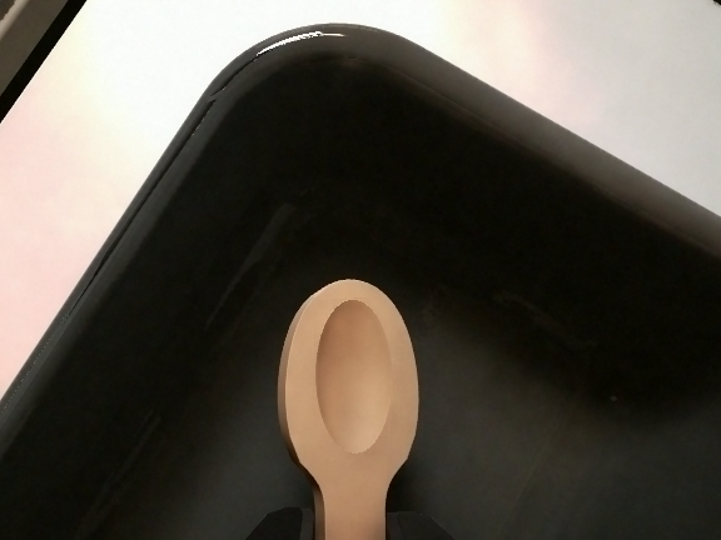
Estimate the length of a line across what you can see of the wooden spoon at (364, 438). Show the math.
Physical size ≈ 3.3 cm
Opposite edges: (283, 438), (414, 438)
Size in pixels = 414 − 283 = 131 px
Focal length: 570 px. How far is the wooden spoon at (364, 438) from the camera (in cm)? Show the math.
Distance = focal length × physical size ÷ size in pixels = 570 × 3.3 ÷ 131 = 14.4 cm
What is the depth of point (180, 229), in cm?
14.9
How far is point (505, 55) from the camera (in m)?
0.146
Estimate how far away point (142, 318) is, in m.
0.156
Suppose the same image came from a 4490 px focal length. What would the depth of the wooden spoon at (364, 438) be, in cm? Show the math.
Distance = focal length × physical size ÷ size in pixels = 4490 × 3.3 ÷ 131 = 113.1 cm
